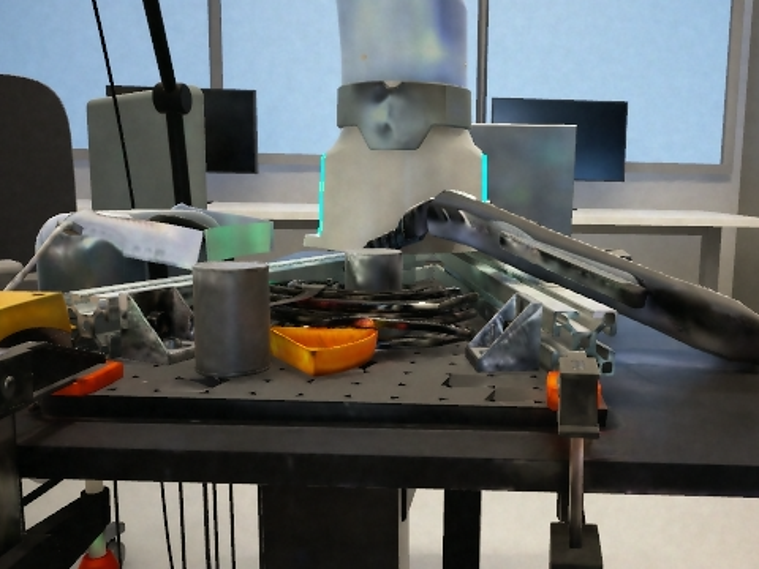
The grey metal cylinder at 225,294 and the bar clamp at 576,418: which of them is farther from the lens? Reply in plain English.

The farther one is the grey metal cylinder.

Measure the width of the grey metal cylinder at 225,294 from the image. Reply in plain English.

Looks like 41 mm.

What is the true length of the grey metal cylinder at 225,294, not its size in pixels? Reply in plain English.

Maybe 70 mm.

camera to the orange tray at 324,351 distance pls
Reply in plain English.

Roughly 413 mm from the viewpoint.

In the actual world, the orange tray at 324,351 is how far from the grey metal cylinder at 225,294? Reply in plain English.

The distance is about 64 mm.

